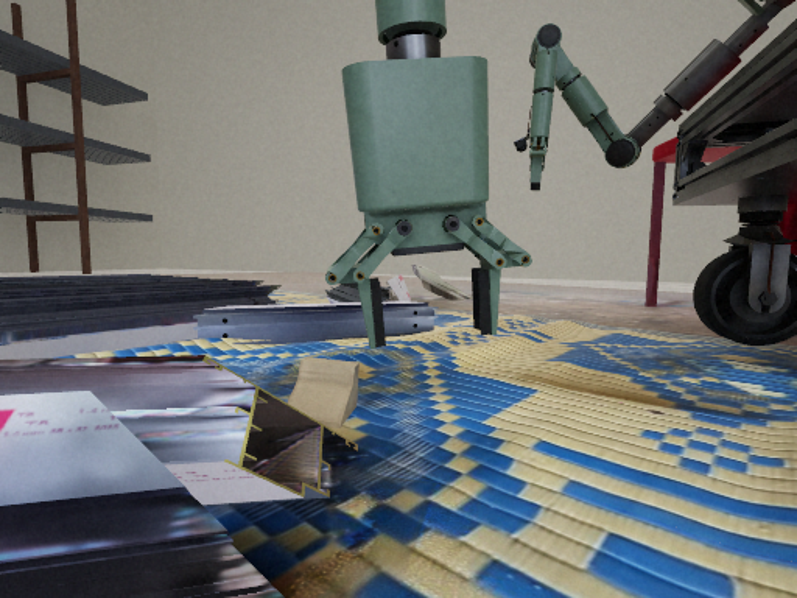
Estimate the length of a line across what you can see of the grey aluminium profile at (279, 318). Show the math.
True span ≈ 6.0 cm
Endpoints: (279, 305), (280, 343)
Apparent span = sqrt((280 - 279)^2 + (343 - 305)^2) = 38 px
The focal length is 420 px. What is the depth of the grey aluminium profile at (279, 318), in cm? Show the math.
Depth = focal length * true span / apparent span = 420 * 6.0 / 38 = 66.3 cm
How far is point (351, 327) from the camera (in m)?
0.68
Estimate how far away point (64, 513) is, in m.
0.12
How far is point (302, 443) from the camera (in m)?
0.25
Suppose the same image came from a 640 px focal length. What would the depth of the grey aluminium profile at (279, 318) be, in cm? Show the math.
Depth = focal length * true span / apparent span = 640 * 6.0 / 38 = 101.1 cm
